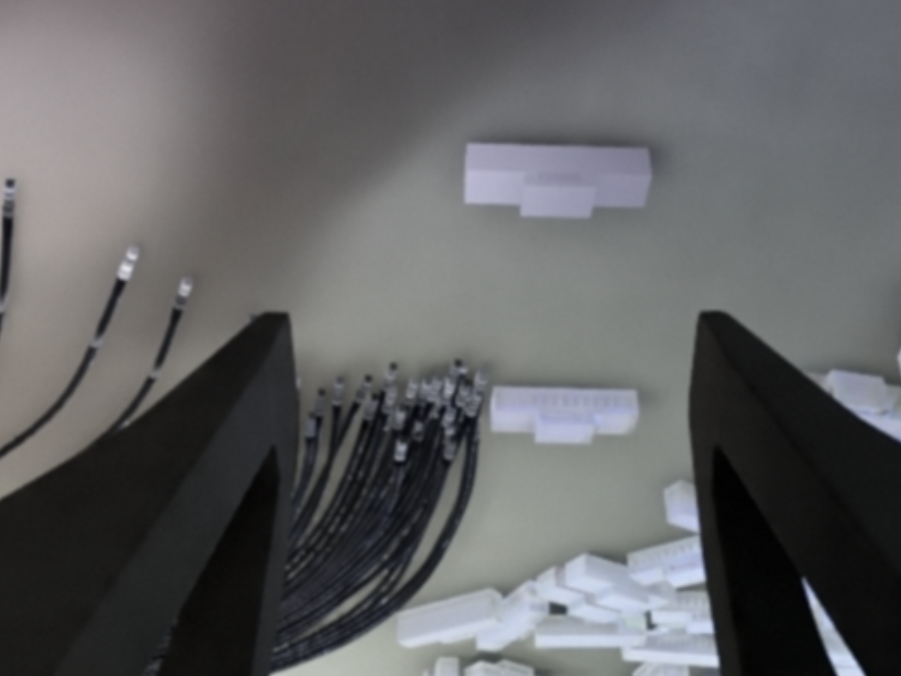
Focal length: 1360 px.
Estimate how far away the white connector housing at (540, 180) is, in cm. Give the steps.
True size ≈ 2.8 cm
Edges: (465, 178), (649, 183)
Apparent size = √((649 - 465)² + (183 - 178)²) = 184 px
Depth = focal length · true size / apparent size = 1360 · 2.8 / 184 = 20.7 cm
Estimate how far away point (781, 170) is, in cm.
21.4
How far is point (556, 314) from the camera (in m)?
0.24
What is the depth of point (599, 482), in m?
0.30
